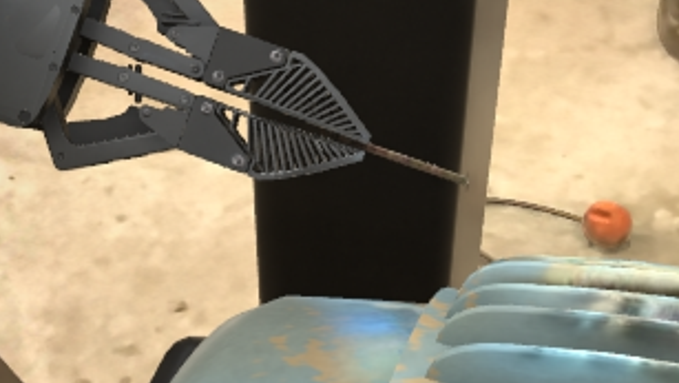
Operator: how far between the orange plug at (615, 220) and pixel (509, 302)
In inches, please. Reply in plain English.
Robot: That's roughly 63.9 inches.
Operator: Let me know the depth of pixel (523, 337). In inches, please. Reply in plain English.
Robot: Roughly 12.5 inches.
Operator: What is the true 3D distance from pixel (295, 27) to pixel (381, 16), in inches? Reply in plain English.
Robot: Straight line: 2.3 inches.
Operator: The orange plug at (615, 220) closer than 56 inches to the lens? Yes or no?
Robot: no
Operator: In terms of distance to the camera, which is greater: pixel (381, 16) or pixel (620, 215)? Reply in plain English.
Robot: Farther: pixel (620, 215)
